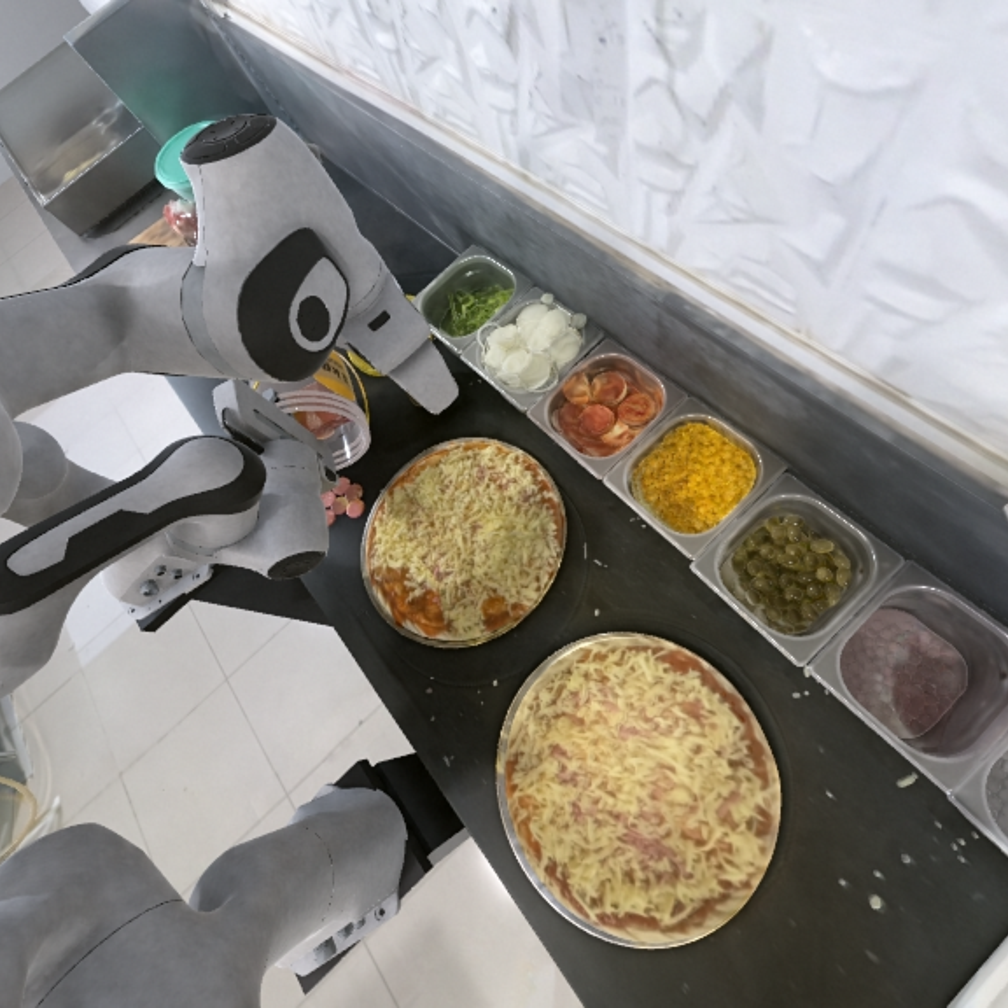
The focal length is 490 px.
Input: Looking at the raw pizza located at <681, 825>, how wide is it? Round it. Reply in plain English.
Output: 13 inches wide.
